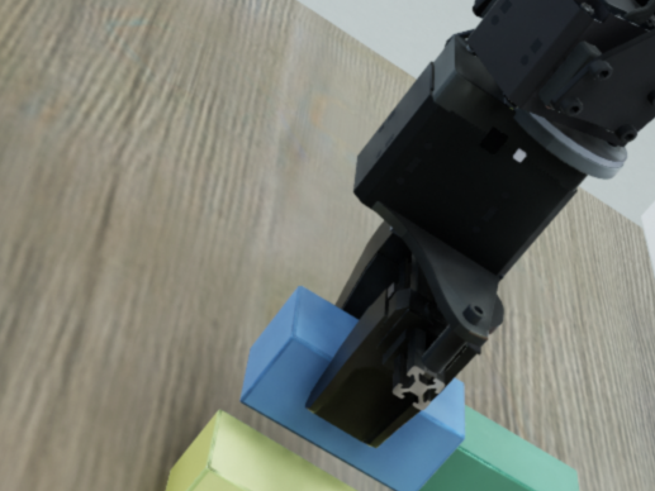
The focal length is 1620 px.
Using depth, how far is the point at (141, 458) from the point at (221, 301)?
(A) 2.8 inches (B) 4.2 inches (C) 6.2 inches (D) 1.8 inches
(B)
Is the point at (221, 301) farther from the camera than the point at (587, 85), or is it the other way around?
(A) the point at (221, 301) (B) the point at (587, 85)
(A)
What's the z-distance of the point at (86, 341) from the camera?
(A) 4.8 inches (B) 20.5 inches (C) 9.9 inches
(B)
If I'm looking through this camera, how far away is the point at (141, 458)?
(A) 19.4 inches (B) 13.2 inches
(A)
